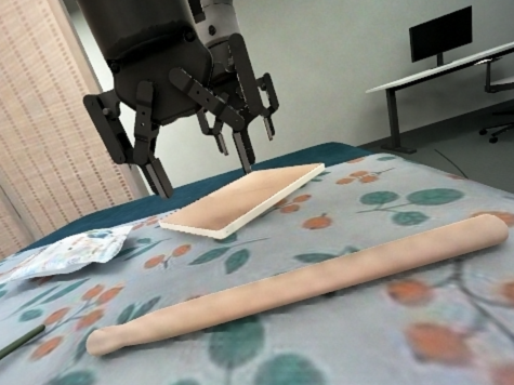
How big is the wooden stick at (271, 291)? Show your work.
Actual size: about 23.0 cm
Endpoints: (86, 345), (506, 224)
Size in the image = sqrt((506 - 86)^2 + (345 - 224)^2) = 437 px
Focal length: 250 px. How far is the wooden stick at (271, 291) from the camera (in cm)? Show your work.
Depth = focal length * actual size / size in the image = 250 * 23.0 / 437 = 13.2 cm
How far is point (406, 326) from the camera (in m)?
0.11
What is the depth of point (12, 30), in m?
0.62
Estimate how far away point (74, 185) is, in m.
0.76
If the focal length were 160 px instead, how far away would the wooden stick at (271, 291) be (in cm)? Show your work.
Depth = focal length * actual size / size in the image = 160 * 23.0 / 437 = 8.4 cm
